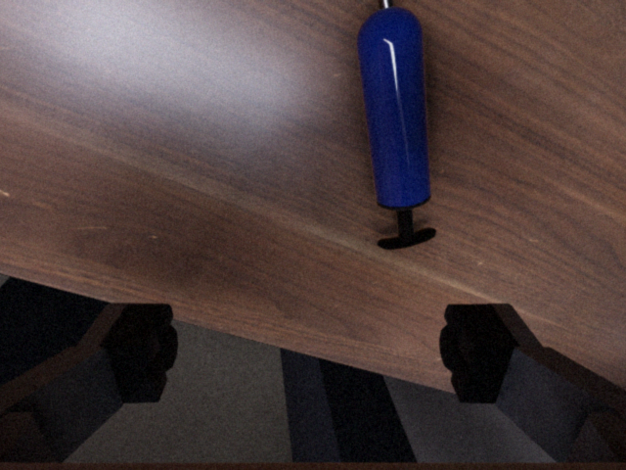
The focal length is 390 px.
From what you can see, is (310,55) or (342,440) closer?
(310,55)

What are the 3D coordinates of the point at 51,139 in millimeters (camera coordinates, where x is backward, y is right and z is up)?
(-228, -155, 57)

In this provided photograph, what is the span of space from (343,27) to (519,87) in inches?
4.91

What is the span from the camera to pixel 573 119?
0.28 meters

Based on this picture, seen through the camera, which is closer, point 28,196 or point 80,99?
point 80,99

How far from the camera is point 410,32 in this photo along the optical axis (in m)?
0.20

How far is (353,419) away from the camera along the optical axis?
2.031 feet

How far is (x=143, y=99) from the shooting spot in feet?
0.74

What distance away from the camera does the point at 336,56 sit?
232 mm

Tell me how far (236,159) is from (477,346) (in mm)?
201

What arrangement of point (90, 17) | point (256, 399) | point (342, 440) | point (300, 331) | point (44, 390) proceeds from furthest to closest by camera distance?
point (256, 399), point (342, 440), point (300, 331), point (90, 17), point (44, 390)

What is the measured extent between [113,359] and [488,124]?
0.27 meters

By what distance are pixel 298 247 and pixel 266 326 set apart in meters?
0.08

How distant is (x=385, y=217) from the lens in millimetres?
288

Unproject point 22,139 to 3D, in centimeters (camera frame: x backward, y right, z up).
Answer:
(-22.5, -17.1, 5.6)

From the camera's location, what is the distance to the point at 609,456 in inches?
2.43

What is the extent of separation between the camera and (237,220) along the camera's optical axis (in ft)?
0.89

